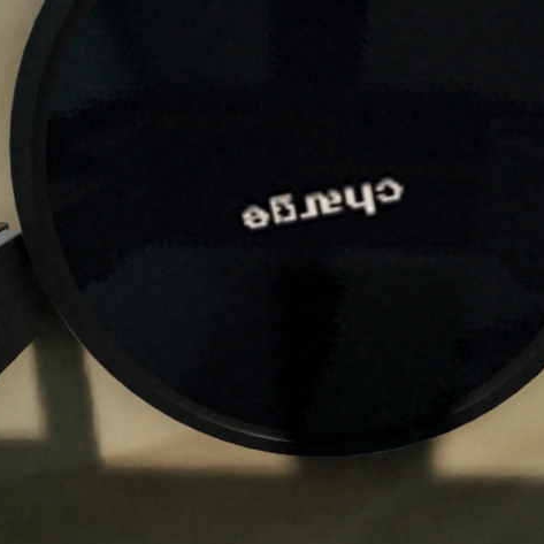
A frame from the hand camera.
Operator: remaining TCP advance to the point at [96, 526]?
Robot: 9 millimetres.
Operator: What lateral and vertical jog brings the TCP onto the line toward the point at [96, 526]?
A) 46 millimetres to the left, 59 millimetres up
B) 46 millimetres to the right, 59 millimetres up
C) 46 millimetres to the right, 59 millimetres down
D) 46 millimetres to the left, 59 millimetres down
Robot: D) 46 millimetres to the left, 59 millimetres down
